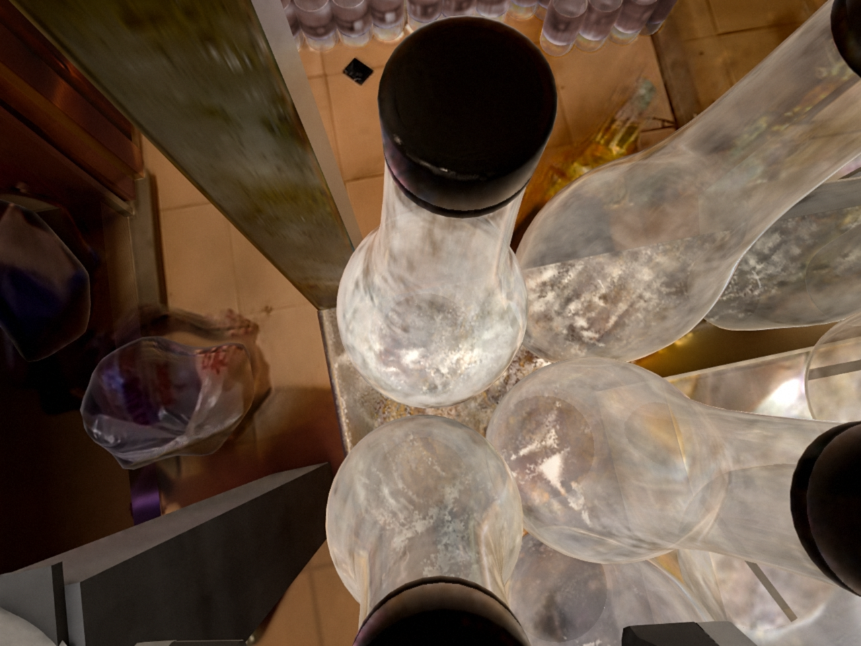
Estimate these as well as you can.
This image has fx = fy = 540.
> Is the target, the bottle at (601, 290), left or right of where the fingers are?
Pretty sure it's right.
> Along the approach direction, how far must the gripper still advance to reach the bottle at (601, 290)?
Looks like 13.3 centimetres.
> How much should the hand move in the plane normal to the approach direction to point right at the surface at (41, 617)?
The alignment correction needed for the surface at (41, 617) in gripper coordinates is 23.8 centimetres to the left and 12.0 centimetres down.
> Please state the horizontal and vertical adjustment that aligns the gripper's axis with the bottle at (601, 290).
Move 6.9 centimetres to the right and 7.0 centimetres up.
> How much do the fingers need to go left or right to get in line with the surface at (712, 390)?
I'd say 14.1 centimetres to the right.
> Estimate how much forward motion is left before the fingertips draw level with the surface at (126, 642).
31.0 centimetres or so.
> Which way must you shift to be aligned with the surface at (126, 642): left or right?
That's left.
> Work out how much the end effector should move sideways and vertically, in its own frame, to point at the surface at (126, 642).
Aligning the claw with the surface at (126, 642) in the gripper frame takes 21.3 centimetres to the left and 16.3 centimetres down.
